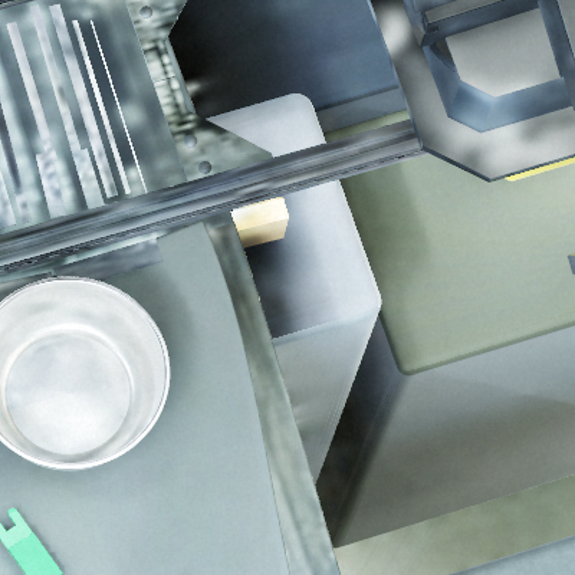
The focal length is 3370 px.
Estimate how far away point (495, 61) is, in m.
2.030
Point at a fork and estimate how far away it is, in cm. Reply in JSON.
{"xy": [19, 542], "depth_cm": 201.0}
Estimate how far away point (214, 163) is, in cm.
209.5
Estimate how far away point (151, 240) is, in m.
2.079
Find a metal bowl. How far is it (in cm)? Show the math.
Position in the image: (62, 411)
Opposite edges: (0, 302), (139, 441)
Size in pixels = sqrt((139 - 0)^2 + (441 - 302)^2) = 197 px
Real size: about 11.9 cm
Depth = focal length * real size / size in pixels = 3370 * 11.9 / 197 = 203.6 cm
